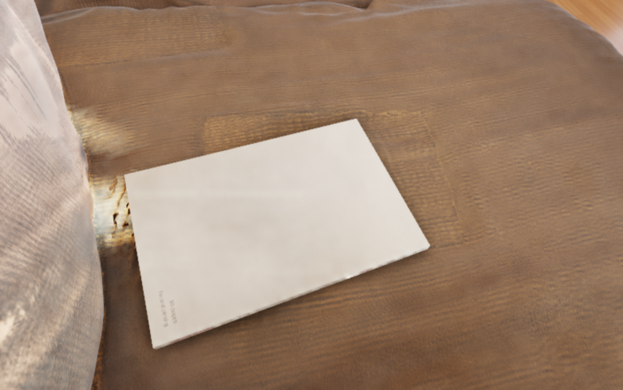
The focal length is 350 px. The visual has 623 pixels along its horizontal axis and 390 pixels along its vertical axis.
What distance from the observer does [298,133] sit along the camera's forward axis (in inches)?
11.26

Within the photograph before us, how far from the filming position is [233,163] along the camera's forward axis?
0.265 metres

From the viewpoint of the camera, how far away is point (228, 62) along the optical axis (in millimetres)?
326

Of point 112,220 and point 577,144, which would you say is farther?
point 577,144

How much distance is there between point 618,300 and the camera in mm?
243

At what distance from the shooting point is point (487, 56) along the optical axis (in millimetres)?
364

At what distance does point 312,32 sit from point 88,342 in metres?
0.332

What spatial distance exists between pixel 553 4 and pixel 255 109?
1.391 ft

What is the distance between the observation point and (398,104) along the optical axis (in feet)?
1.049

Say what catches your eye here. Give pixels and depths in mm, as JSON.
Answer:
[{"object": "thin cream book", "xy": [247, 247], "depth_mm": 233}]

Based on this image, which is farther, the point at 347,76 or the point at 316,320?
the point at 347,76

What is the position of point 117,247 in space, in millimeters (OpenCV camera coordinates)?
(-132, 36, 238)

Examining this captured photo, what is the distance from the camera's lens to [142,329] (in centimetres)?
20.9

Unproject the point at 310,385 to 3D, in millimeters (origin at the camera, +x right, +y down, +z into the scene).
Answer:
(-1, 108, 199)

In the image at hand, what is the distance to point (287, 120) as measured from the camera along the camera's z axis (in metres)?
0.303

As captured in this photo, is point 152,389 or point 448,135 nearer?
point 152,389

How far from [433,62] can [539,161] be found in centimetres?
13.9

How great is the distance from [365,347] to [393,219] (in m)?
0.090
